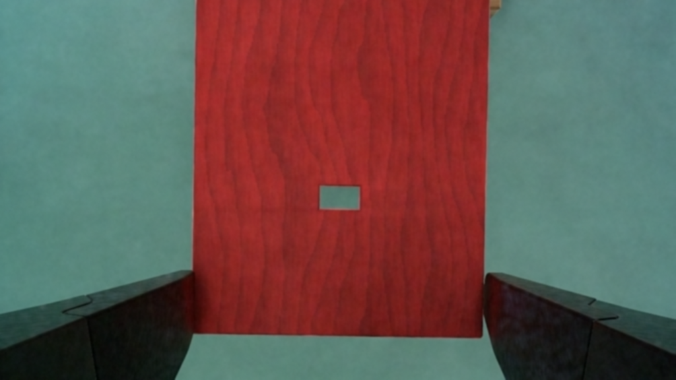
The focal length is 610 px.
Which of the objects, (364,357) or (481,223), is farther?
(364,357)

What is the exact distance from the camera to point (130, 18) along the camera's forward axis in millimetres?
262

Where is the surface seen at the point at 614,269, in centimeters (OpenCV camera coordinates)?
(12.0, 3.5, 26.4)

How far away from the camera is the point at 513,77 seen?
0.864 ft

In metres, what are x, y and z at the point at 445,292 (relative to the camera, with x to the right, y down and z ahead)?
(0.026, 0.024, 0.144)

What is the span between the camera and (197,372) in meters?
0.263

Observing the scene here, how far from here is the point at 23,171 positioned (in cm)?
26.2

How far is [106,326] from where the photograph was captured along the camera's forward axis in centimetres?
10.0

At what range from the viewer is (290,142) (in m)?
0.143

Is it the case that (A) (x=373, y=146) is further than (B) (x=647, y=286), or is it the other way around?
(B) (x=647, y=286)

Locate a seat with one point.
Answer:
[405,126]

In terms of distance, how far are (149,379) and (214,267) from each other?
0.033 meters

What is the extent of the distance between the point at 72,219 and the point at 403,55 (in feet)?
0.595

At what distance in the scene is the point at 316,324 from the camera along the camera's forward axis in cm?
14.4

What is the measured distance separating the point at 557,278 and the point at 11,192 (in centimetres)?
23.9

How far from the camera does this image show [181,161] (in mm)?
262

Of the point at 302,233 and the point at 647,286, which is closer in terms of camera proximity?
the point at 302,233

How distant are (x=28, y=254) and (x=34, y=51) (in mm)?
87
